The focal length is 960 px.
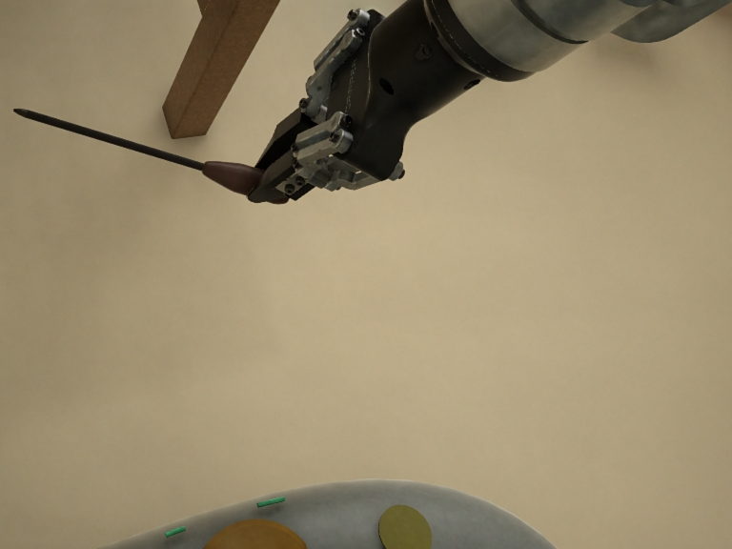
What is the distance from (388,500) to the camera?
628 millimetres

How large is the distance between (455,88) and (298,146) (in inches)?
3.67

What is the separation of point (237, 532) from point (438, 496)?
5.96 inches

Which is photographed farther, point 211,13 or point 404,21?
point 211,13

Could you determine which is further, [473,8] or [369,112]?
[369,112]

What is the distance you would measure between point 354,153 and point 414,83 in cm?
4.2

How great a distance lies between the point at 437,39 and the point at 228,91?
474mm

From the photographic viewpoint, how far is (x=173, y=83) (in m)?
0.88

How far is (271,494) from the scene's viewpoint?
0.65 meters

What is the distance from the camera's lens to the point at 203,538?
22.74 inches

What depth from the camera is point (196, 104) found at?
0.86 meters

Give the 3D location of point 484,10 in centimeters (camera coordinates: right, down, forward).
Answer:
(4.6, -10.4, 37.5)

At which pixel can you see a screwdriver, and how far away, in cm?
(247,174), 53.8 cm

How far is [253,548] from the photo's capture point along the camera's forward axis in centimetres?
56.5

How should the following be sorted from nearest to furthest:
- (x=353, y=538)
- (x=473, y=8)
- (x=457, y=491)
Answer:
1. (x=473, y=8)
2. (x=353, y=538)
3. (x=457, y=491)

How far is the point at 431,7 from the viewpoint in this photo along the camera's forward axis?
39.2cm

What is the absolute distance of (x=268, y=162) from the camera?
544 mm

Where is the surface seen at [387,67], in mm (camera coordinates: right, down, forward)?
(10, -93, 429)

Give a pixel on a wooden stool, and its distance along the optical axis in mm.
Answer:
[221, 66], 800 mm
